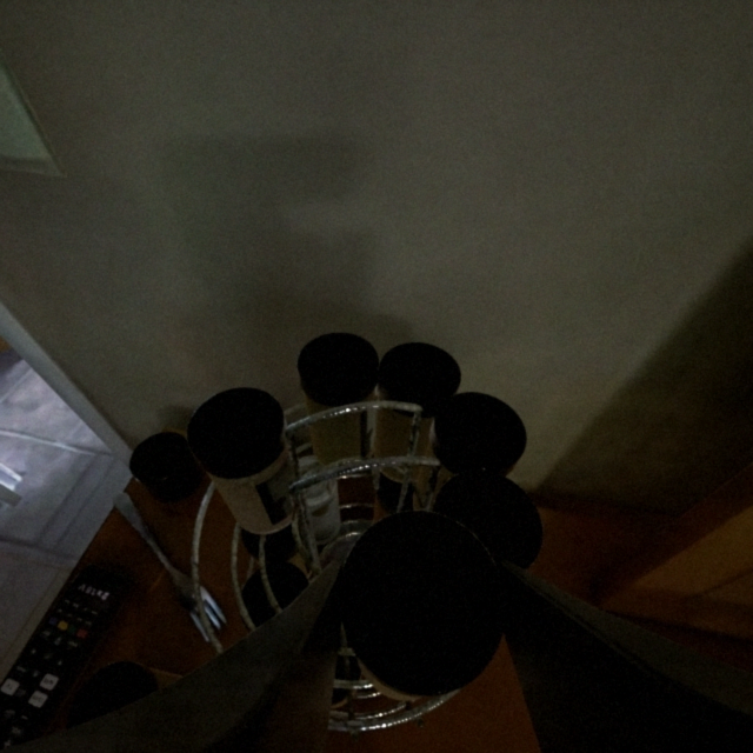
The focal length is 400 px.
From the wrist cam's point of view, where is the remote control relative to the gripper's aim, horizontally and vertically?
[1] 249 mm left; 226 mm up
[2] 249 mm right; 226 mm up
[3] 249 mm left; 226 mm down
[4] 249 mm right; 226 mm down
3
The seasoning rack @ column 352, row 533 — how far ahead of the fingertips along the approach axis?
[1] 88 mm
[2] 50 mm
[3] 278 mm
[4] 157 mm
4
How much do the fingers need to go left or right to get in line with the seasoning rack @ column 352, row 533?
[1] 31 mm left
[2] 31 mm right
1
How far back from the lens is the remote control?
[1] 298 mm
[2] 568 mm
1
